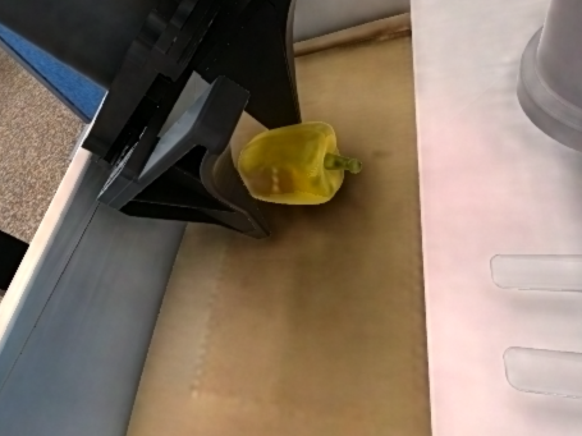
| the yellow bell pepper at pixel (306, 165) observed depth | 19.1 cm |
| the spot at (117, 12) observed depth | 11.3 cm |
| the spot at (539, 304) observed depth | 8.3 cm |
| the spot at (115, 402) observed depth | 19.4 cm |
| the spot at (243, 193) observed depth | 16.3 cm |
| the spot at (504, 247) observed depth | 9.0 cm |
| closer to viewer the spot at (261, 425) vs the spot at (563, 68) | the spot at (563, 68) |
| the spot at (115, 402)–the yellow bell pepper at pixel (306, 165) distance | 15.0 cm |
